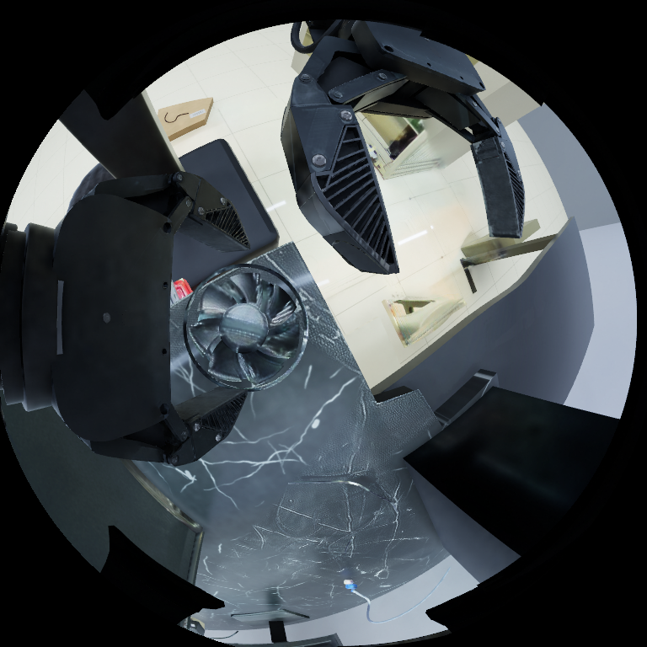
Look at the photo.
range offset the spot at <404, 302> behind the spot at <224, 327> = 69 centimeters
range offset the black cooling fan at <248, 326> behind the spot at <162, 315> = 10 centimeters
range offset the cardboard box at <184, 125> behind the spot at <223, 399> = 67 centimeters
range offset the spot at <518, 419> behind the spot at <312, 142> = 15 centimeters
distance camera to the spot at <197, 237> = 13 centimeters
